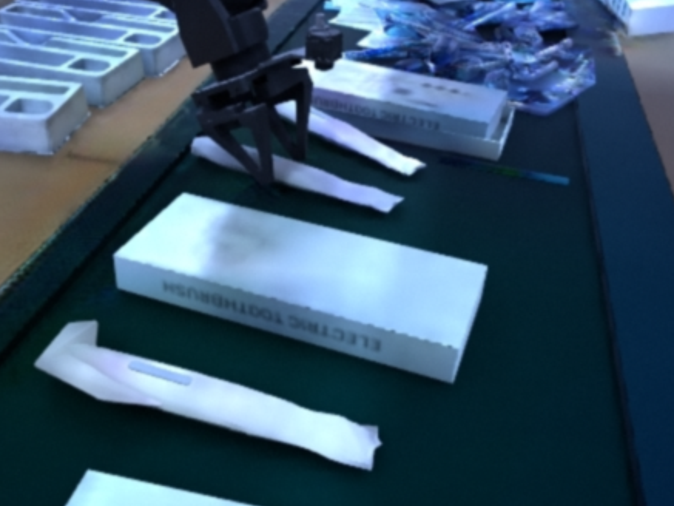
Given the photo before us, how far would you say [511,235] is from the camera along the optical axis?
0.701 metres

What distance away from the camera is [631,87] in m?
1.019

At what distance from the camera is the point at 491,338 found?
0.574 metres

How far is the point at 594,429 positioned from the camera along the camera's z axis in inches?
19.80

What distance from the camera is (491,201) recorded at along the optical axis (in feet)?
2.468

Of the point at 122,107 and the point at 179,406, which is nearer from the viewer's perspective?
the point at 179,406

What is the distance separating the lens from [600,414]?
51.5 cm

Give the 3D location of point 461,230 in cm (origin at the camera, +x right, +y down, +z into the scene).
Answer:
(11.4, -2.1, 70.2)

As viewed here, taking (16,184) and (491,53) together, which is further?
(491,53)

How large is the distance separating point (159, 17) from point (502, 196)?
56.4 centimetres

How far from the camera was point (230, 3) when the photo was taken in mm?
674

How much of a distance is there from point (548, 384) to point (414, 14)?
0.840 m

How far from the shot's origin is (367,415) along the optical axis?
0.499m

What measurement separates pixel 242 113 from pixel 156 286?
0.598 ft

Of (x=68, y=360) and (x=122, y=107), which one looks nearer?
(x=68, y=360)

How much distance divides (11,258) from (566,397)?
43.0 centimetres

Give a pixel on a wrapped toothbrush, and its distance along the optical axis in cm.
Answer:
[301, 178], 72.8 cm

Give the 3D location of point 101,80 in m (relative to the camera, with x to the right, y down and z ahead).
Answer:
(-0.260, -0.190, 0.837)
